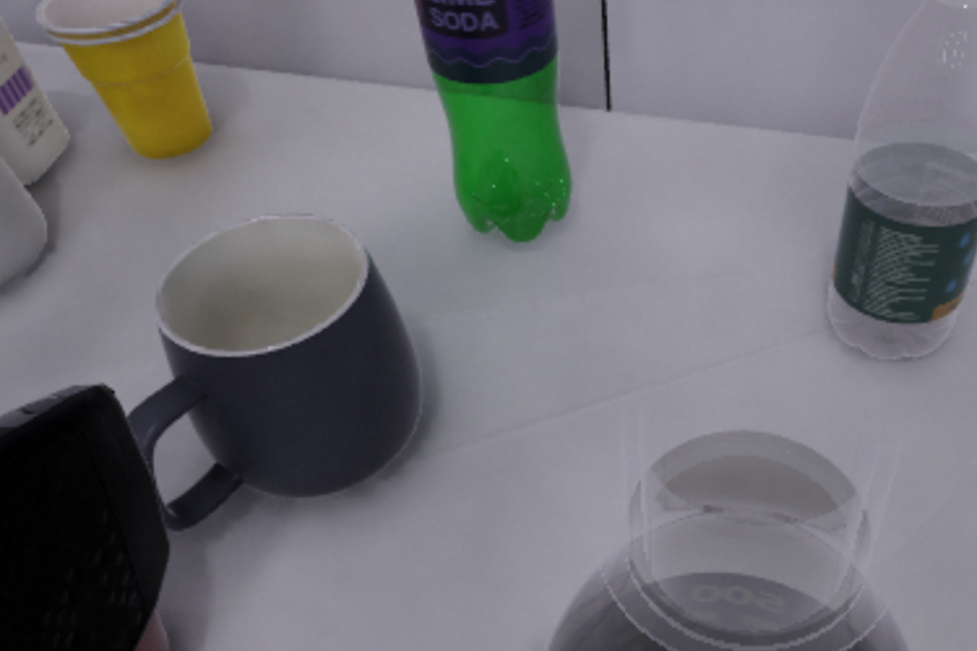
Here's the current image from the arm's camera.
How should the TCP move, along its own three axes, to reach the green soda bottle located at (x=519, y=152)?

5.0 cm to the left, 7.0 cm down and 36.3 cm forward.

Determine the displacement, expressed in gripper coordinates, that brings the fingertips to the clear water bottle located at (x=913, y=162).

10.6 cm to the right, 4.6 cm down and 26.1 cm forward.

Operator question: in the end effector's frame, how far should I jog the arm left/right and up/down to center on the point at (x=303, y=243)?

13.3 cm to the left and 8.6 cm down.

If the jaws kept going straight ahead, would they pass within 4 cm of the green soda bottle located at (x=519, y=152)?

No.

